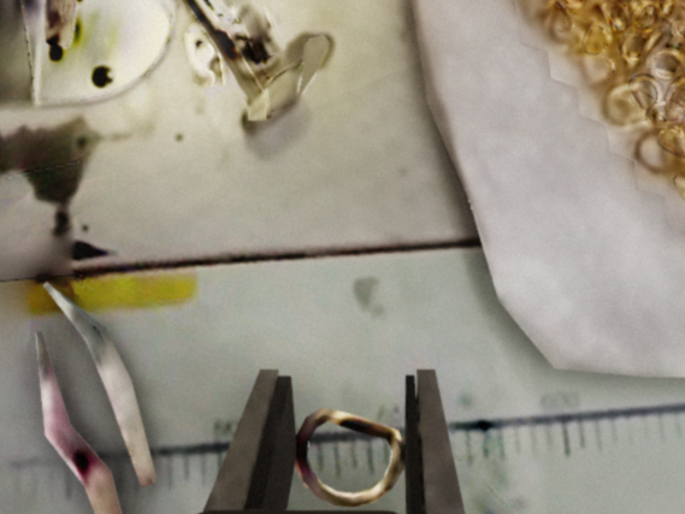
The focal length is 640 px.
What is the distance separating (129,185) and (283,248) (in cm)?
5.4

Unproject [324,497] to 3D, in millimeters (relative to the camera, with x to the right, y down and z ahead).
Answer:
(-4, 57, 154)

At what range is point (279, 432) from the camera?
5.16 inches

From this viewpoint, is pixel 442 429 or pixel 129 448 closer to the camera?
pixel 442 429

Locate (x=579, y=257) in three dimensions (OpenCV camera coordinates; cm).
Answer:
(7.1, 0.0, 18.6)

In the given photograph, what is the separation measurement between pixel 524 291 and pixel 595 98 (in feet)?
0.228

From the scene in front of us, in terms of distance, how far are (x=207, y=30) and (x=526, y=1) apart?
104 mm

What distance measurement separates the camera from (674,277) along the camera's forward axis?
19.0 cm

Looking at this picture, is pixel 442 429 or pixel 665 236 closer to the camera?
pixel 442 429

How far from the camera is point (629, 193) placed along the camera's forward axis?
193mm

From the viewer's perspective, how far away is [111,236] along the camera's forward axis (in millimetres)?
209

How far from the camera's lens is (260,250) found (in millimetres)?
206

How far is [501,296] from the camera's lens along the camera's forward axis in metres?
0.181

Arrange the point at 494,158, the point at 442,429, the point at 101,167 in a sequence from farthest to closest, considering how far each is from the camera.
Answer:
the point at 101,167
the point at 494,158
the point at 442,429

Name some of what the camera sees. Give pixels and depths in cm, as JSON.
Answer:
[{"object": "small metal attachment", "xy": [208, 47], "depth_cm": 20.7}, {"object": "thread snips", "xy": [59, 431], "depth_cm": 19.6}, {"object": "white paper sheet", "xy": [651, 311], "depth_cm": 18.5}, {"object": "metal ring", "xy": [329, 414], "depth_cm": 15.1}]

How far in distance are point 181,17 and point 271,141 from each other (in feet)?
0.172

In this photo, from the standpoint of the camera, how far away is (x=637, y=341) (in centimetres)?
18.1

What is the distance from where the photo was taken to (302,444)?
0.502 ft
